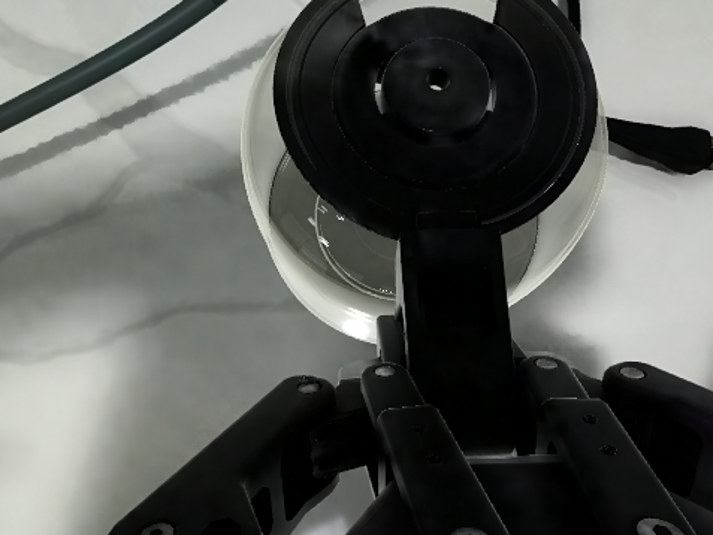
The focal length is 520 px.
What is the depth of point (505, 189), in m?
0.143
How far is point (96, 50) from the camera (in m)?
0.260
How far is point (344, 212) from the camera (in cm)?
13.9
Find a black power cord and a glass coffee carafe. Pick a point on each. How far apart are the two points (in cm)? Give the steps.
Black power cord: at (652, 144), depth ≈ 22.8 cm
Glass coffee carafe: at (465, 184), depth ≈ 14.4 cm
Difference across the image ≈ 10.8 cm
Depth difference = 22.8 - 14.4 = 8.4 cm
Total distance = √(difference across the image² + depth difference²) = √(10.8² + 8.4²) = 13.7 cm
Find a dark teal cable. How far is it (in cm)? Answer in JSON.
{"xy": [184, 20], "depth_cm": 18.9}
